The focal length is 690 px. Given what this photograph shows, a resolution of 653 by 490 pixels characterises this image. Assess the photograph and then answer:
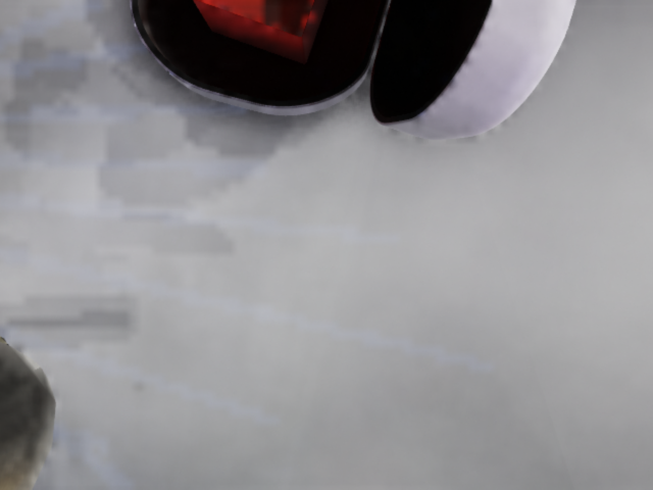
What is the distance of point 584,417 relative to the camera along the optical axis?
20.3 cm

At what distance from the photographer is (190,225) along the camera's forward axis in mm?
204

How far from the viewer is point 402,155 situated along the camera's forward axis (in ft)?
0.664

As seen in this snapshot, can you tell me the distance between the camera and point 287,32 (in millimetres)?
170

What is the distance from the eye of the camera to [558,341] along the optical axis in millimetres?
203

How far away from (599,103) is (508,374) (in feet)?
0.276

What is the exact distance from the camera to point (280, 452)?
205 millimetres

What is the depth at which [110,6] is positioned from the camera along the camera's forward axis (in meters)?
0.203

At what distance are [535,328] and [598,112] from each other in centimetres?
6.6

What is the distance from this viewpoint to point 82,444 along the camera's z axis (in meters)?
0.206

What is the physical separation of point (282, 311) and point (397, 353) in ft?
0.120

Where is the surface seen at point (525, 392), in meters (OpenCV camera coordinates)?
(0.059, 0.044, 0.203)

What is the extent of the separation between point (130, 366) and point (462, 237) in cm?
10.6

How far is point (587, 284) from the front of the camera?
0.664 feet

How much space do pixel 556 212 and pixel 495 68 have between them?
0.293 ft

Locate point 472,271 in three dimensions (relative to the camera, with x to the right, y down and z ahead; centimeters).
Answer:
(4.3, 0.8, 20.3)

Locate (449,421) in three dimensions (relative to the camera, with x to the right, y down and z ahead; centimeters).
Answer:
(3.7, 5.2, 20.4)

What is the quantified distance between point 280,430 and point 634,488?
0.351 feet
